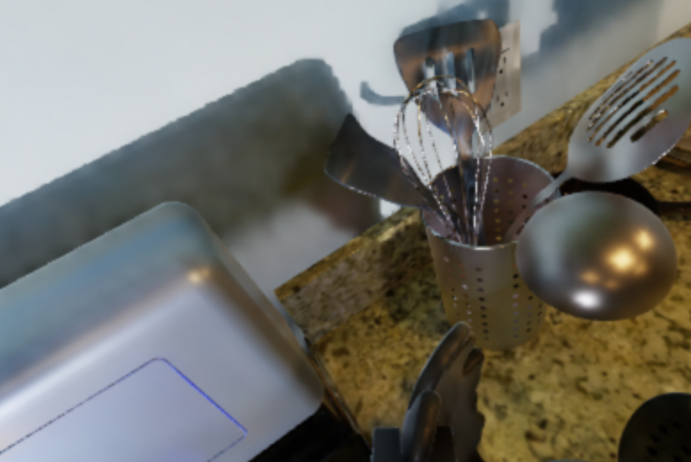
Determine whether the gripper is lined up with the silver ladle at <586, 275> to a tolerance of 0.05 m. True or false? false
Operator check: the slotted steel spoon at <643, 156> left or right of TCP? right
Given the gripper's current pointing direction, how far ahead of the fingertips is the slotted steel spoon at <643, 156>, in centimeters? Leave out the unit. 16.2
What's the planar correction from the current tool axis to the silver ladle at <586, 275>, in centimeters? 10.3 right / 1.6 up
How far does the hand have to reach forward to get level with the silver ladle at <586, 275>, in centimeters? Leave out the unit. 11.7
